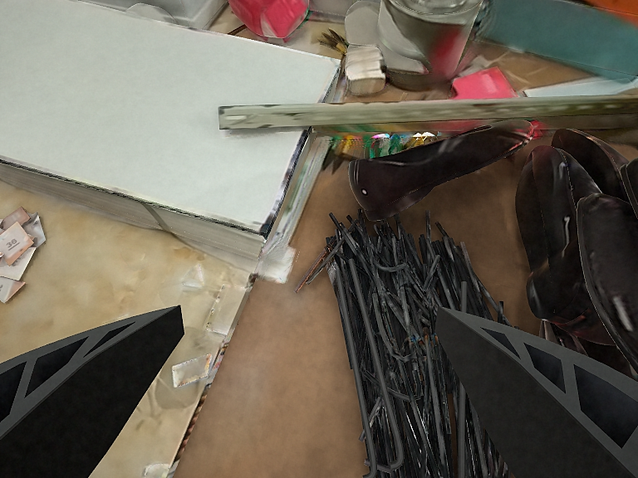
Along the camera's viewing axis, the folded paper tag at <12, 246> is 0.38 m out.
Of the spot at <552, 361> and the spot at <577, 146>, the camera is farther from the spot at <577, 146>.
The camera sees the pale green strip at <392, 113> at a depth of 0.39 m.
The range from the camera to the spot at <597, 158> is 0.35 m.
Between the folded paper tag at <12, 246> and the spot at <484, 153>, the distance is 0.54 m.
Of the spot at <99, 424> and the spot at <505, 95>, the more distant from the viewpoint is the spot at <505, 95>.
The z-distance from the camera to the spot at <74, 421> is 0.07 m.
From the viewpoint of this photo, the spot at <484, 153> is 0.35 m away.
